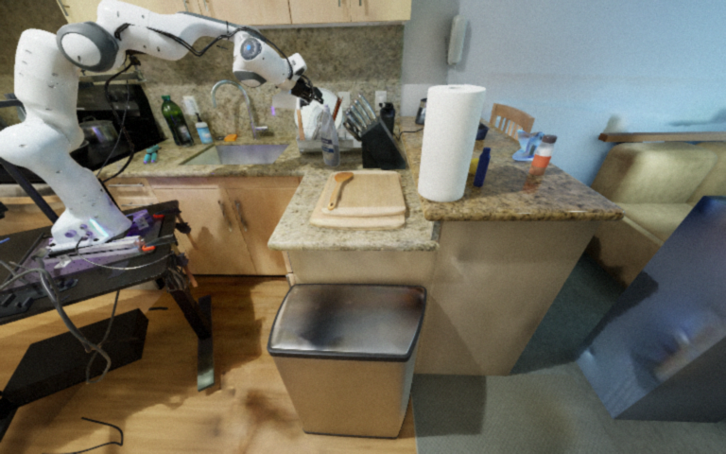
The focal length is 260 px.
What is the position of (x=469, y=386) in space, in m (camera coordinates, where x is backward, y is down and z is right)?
(-1.216, 0.758, 0.506)

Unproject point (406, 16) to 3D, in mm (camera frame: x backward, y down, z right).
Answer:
(-1144, -942, 197)

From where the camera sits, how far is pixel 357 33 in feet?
4.667

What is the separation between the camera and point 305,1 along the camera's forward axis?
3.702 feet

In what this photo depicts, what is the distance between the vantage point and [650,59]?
1.450 m

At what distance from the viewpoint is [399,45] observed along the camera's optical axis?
4.746ft

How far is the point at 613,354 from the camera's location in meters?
1.089

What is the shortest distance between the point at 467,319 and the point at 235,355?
1197mm

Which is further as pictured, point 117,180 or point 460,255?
point 117,180

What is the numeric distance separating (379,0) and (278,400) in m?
1.856

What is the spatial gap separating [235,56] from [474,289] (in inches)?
44.66

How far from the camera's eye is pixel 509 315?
985mm

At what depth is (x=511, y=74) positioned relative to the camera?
4.982 ft

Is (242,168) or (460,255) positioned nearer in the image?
(460,255)

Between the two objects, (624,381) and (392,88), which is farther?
(392,88)

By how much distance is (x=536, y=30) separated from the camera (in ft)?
4.590

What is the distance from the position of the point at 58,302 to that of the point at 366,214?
91.8 centimetres

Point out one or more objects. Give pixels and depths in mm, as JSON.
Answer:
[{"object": "paper towel roll", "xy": [447, 145], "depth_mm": 637}, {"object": "green bottle", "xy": [166, 112], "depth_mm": 1510}, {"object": "smaller wooden cutting board", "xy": [369, 191], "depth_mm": 972}, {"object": "small bottle", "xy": [548, 144], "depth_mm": 803}, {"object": "trash bin", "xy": [362, 388], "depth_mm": 812}]
